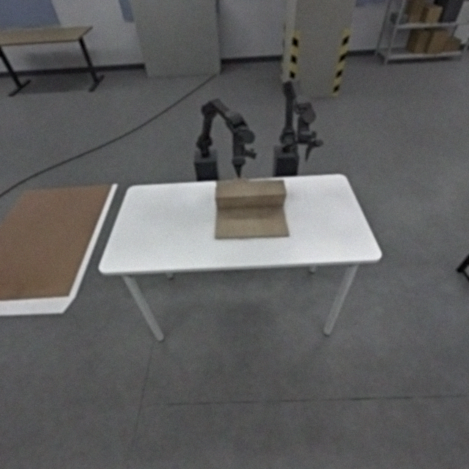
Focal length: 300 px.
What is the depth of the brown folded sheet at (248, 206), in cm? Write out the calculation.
True size: about 33.4 cm
Endpoints: (216, 207), (284, 205)
Size in pixels = sqrt((284 - 216)^2 + (207 - 205)^2) = 68 px
Depth = focal length * true size / size in pixels = 300 * 33.4 / 68 = 147.4 cm
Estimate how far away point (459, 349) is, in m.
1.736
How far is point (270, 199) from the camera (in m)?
1.405
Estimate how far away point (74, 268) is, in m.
2.286
